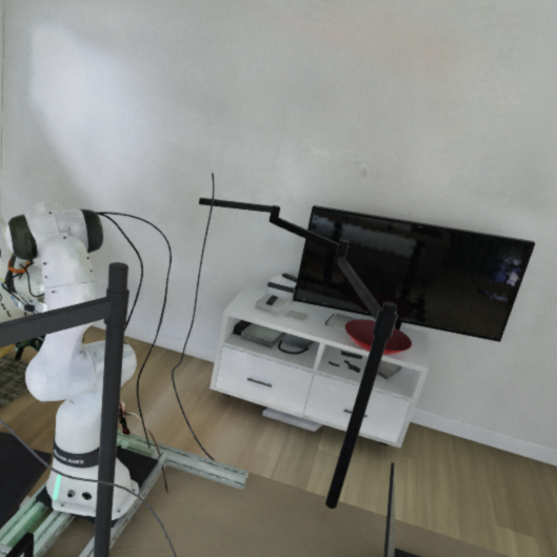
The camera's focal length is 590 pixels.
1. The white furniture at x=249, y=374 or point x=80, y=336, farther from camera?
The white furniture at x=249, y=374
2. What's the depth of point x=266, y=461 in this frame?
About 290 cm
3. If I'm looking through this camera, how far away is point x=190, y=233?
About 350 cm
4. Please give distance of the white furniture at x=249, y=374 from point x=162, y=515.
About 171 cm
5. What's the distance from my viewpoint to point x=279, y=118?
About 319 cm
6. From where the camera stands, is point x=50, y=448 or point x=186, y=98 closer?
Point x=50, y=448
